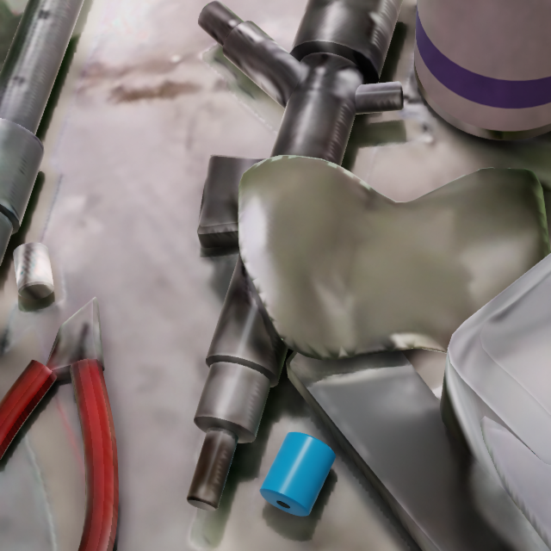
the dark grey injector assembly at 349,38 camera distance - 44.2 cm
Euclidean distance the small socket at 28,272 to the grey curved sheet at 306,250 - 9.5 cm
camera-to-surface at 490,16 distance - 39.7 cm
